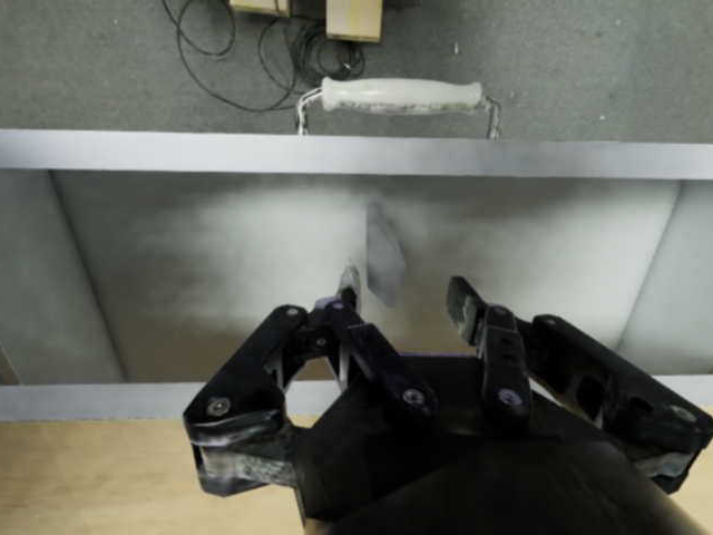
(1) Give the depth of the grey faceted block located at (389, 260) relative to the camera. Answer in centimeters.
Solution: 19.0cm.
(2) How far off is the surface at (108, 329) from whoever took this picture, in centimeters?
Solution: 30.6cm.
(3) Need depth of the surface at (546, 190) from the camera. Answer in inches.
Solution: 10.0in.
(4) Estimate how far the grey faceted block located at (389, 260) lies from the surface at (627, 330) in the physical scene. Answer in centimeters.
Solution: 30.5cm.
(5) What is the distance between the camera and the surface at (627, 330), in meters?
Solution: 0.303m.
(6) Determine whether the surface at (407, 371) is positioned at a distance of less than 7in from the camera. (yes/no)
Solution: Yes.
